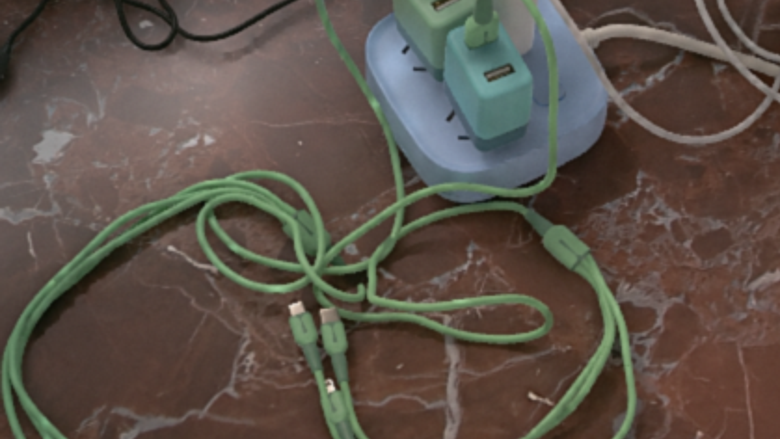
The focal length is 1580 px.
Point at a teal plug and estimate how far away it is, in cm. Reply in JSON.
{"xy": [496, 79], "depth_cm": 68.1}
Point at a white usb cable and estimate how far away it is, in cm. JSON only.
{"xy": [739, 67], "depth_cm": 72.8}
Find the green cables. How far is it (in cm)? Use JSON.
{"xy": [332, 339], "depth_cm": 69.2}
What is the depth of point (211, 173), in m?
0.733
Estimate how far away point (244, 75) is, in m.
0.758
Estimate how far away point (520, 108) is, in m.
0.691
